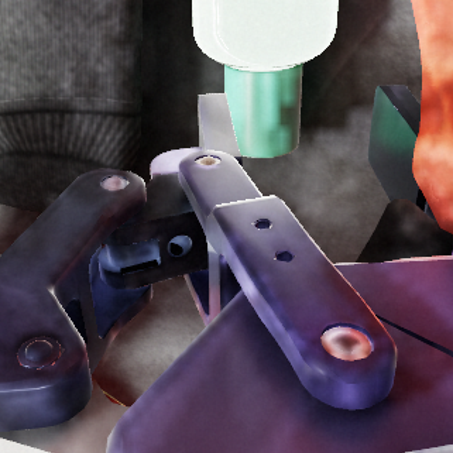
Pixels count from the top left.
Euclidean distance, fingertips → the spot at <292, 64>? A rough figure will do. 0.02 m
